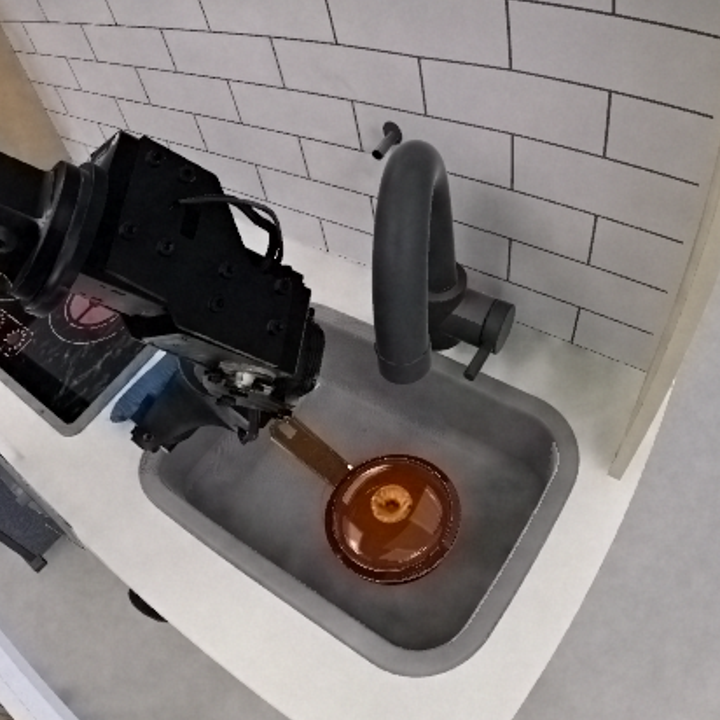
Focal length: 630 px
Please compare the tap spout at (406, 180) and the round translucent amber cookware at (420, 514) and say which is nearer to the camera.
The tap spout.
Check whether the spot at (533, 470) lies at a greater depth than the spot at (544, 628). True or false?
True.
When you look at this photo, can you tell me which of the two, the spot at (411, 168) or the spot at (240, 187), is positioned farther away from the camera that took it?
The spot at (240, 187).
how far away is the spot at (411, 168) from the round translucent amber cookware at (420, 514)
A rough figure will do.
21 centimeters.
